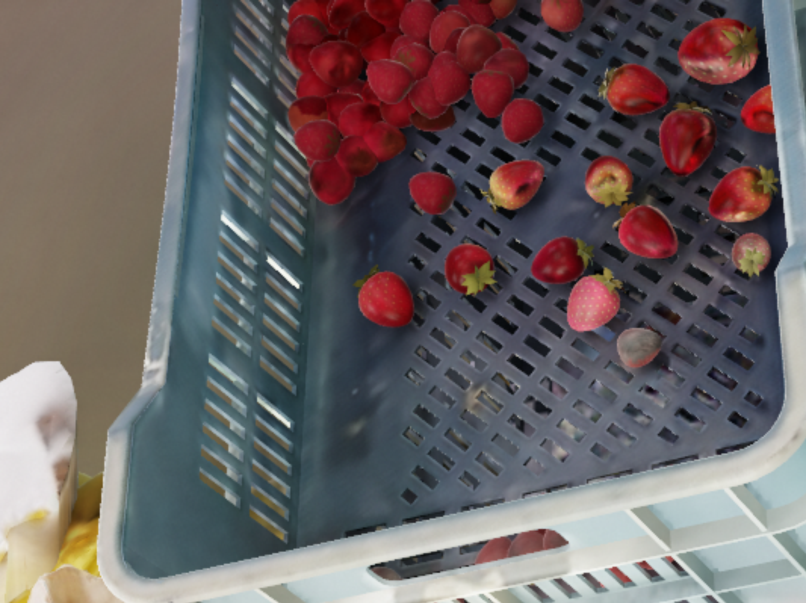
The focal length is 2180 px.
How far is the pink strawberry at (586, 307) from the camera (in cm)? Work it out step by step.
Real size ~ 3.7 cm
Edges: (570, 324), (615, 279)
Size in pixels = sqrt((615 - 570)**2 + (324 - 279)**2) = 64 px
Distance from the camera = focal length * real size / size in pixels = 2180 * 3.7 / 64 = 126.0 cm
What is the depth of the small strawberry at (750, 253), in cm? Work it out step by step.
Real size ~ 2.2 cm
Edges: (738, 269), (763, 238)
Size in pixels = sqrt((763 - 738)**2 + (269 - 238)**2) = 40 px
Distance from the camera = focal length * real size / size in pixels = 2180 * 2.2 / 40 = 119.9 cm
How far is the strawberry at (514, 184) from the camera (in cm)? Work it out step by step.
Real size ~ 4.0 cm
Edges: (487, 201), (542, 167)
Size in pixels = sqrt((542 - 487)**2 + (201 - 167)**2) = 65 px
Distance from the camera = focal length * real size / size in pixels = 2180 * 4.0 / 65 = 134.2 cm
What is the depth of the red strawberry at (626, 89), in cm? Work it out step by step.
Real size ~ 4.2 cm
Edges: (599, 89), (668, 89)
Size in pixels = 668 - 599 = 69 px
Distance from the camera = focal length * real size / size in pixels = 2180 * 4.2 / 69 = 132.7 cm
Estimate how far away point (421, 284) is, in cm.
134.4
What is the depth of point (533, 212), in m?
1.331
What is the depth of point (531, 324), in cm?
128.9
